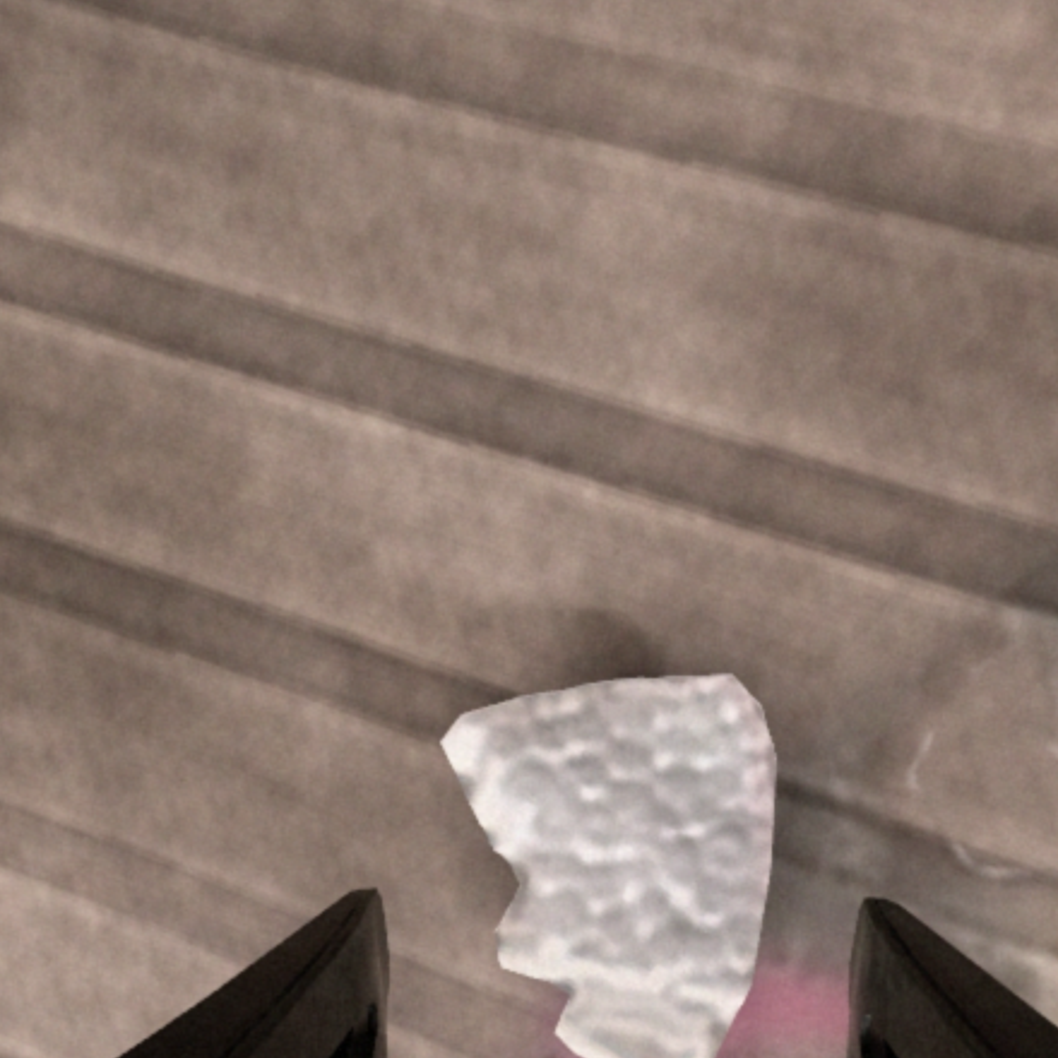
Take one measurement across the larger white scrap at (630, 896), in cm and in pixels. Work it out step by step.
True span: about 3.5 cm
Edge pixels: (495, 933), (771, 859)
Apparent span = sqrt((771 - 495)^2 + (933 - 859)^2) = 286 px
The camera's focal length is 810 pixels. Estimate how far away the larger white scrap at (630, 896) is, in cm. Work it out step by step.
Depth = focal length * true span / apparent span = 810 * 3.5 / 286 = 9.9 cm
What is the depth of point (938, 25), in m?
0.101
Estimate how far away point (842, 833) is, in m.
0.114
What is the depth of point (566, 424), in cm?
11.5
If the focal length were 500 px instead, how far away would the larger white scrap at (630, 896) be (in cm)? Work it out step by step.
Depth = focal length * true span / apparent span = 500 * 3.5 / 286 = 6.1 cm
